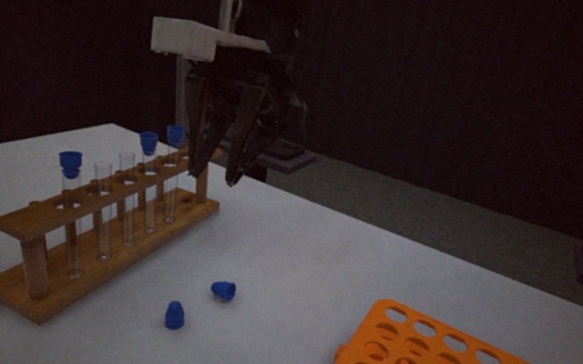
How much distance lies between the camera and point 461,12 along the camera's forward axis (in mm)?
1901

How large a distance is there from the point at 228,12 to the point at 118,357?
0.255 meters

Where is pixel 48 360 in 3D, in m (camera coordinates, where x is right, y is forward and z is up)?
(-0.170, 0.279, -0.126)

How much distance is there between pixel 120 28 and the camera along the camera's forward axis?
1.792m

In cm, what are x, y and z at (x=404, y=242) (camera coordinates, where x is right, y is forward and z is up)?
(14.0, 49.5, -7.6)

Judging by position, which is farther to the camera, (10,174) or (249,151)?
(10,174)

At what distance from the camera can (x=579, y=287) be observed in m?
1.538

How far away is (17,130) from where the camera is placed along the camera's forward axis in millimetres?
1546

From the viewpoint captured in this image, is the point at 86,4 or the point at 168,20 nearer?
the point at 168,20

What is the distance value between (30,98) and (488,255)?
6.435ft

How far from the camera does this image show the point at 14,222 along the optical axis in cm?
28.3

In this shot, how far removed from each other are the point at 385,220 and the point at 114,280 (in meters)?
1.587

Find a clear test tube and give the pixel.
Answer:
(172,194)

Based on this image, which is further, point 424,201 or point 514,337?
point 424,201

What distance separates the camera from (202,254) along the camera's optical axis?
41.7 cm

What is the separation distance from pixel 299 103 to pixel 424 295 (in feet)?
0.771

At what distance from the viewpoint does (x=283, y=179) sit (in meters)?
2.103

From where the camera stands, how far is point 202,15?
24.2cm
